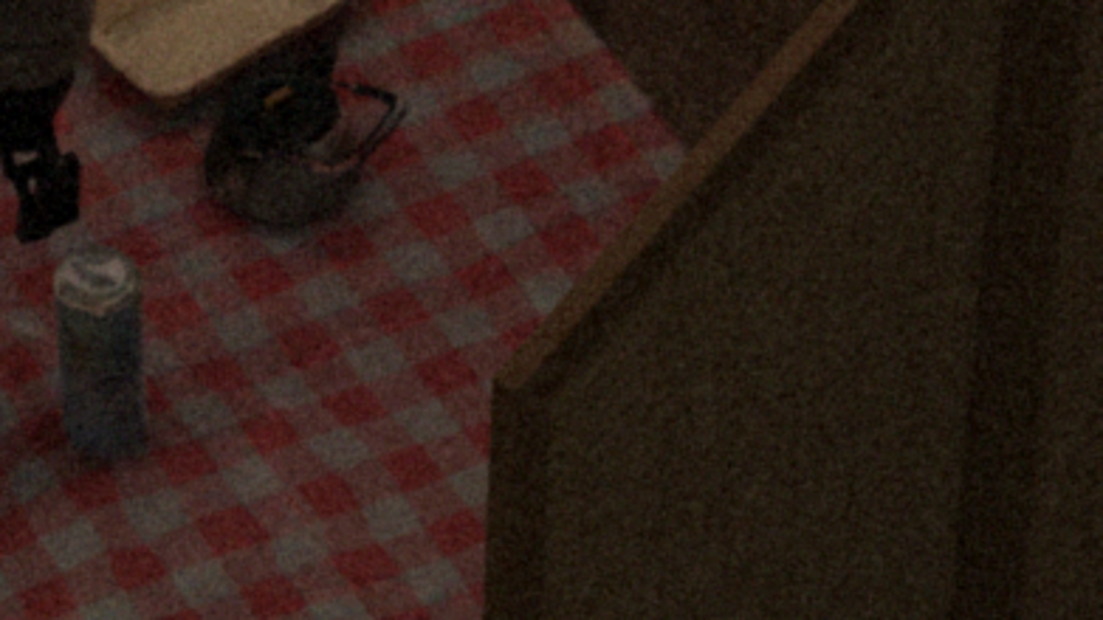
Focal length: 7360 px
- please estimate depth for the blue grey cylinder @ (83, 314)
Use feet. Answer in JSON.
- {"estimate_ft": 15}
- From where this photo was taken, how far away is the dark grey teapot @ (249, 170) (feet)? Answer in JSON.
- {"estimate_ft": 15}
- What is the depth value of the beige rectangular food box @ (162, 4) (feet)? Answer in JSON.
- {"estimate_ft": 16}
